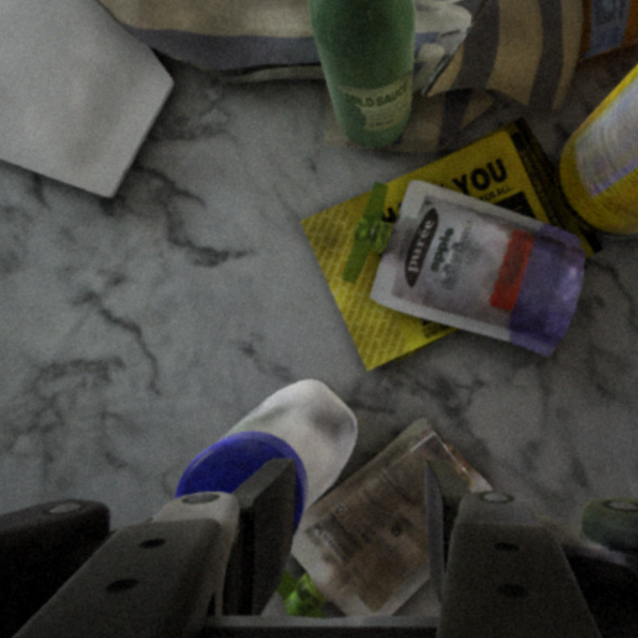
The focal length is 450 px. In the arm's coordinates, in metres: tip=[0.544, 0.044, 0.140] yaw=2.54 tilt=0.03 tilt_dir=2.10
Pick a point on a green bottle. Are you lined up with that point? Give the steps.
Green bottle: at (378, 65)
Where the gripper would land: (363, 417)
Offset right in the picture ≈ 0.006 m
Offset up in the picture ≈ 0.169 m
Picture right, in the arm's axes = (cos(yaw), sin(yaw)) = (cos(2.54), sin(2.54)) = (-0.824, 0.566)
Picture up, in the arm's axes = (-sin(yaw), cos(yaw)) = (-0.566, -0.824)
Move = offset right × picture right + offset up × picture up = 0.006 × (-0.824, 0.566) + 0.169 × (-0.566, -0.824) = (-0.101, -0.136) m
Goal = tip + move = (0.544, 0.044) + (-0.101, -0.136) = (0.443, -0.092) m
Length of the move = √((-0.101)² + (-0.136)²) = 0.169 m
Lined up (within 0.02 m)? 0.169 ≥ 0.02, so no
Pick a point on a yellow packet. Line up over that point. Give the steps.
Yellow packet: at (537, 149)
Where the gripper would land: (363, 417)
Offset right in the picture ≈ 0.114 m
Offset up in the picture ≈ 0.172 m
Picture right, in the arm's axes = (cos(yaw), sin(yaw)) = (cos(2.54), sin(2.54)) = (-0.824, 0.566)
Picture up, in the arm's axes = (-sin(yaw), cos(yaw)) = (-0.566, -0.824)
Move = offset right × picture right + offset up × picture up = 0.114 × (-0.824, 0.566) + 0.172 × (-0.566, -0.824) = (-0.191, -0.077) m
Goal = tip + move = (0.544, 0.044) + (-0.191, -0.077) = (0.353, -0.033) m
Length of the move = √((-0.191)² + (-0.077)²) = 0.206 m
Lined up before moving (within 0.02 m)? 0.206 ≥ 0.02, so no
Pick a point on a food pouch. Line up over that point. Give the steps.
Food pouch: at (436, 271)
Where the gripper would land: (363, 417)
Offset right in the picture ≈ 0.043 m
Offset up in the picture ≈ 0.086 m
Picture right, in the arm's axes = (cos(yaw), sin(yaw)) = (cos(2.54), sin(2.54)) = (-0.824, 0.566)
Picture up, in the arm's axes = (-sin(yaw), cos(yaw)) = (-0.566, -0.824)
Move = offset right × picture right + offset up × picture up = 0.043 × (-0.824, 0.566) + 0.086 × (-0.566, -0.824) = (-0.084, -0.047) m
Goal = tip + move = (0.544, 0.044) + (-0.084, -0.047) = (0.460, -0.003) m
Length of the move = √((-0.084)² + (-0.047)²) = 0.096 m
Lined up before moving (within 0.02 m)? 0.096 ≥ 0.02, so no
